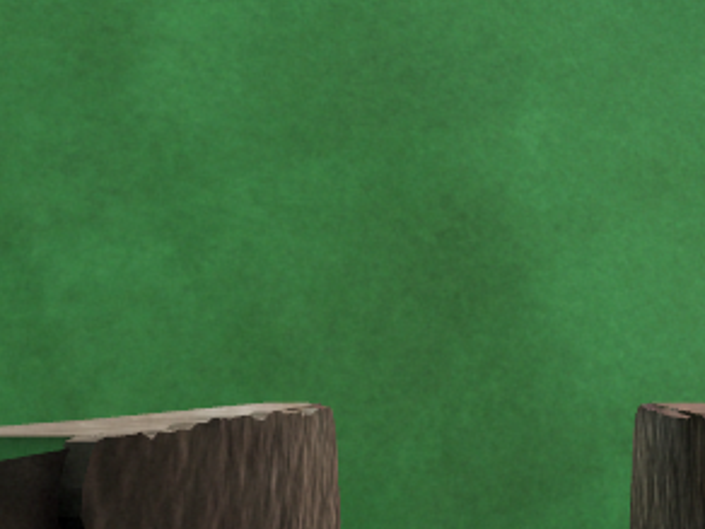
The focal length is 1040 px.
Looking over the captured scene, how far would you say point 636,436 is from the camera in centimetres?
8.3

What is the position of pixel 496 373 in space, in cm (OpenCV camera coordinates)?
(3.0, 2.3, 21.6)

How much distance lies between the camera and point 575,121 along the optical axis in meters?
0.256

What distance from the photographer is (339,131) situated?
0.227 m

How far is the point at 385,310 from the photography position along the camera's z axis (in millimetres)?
212

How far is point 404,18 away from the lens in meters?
0.248

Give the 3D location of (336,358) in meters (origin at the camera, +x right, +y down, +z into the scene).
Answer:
(-0.003, 0.018, 0.204)

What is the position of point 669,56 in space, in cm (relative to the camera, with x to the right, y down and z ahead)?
(8.9, -5.8, 28.2)

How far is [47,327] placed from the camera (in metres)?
0.186

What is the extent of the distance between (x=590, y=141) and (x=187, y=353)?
0.119 metres

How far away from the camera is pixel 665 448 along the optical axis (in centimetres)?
6.9

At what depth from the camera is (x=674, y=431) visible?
66 mm

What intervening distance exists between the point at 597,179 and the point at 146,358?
12.0 centimetres

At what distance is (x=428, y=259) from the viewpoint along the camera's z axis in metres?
0.222

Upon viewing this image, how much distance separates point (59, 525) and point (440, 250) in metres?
0.186

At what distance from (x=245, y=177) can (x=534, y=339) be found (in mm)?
70
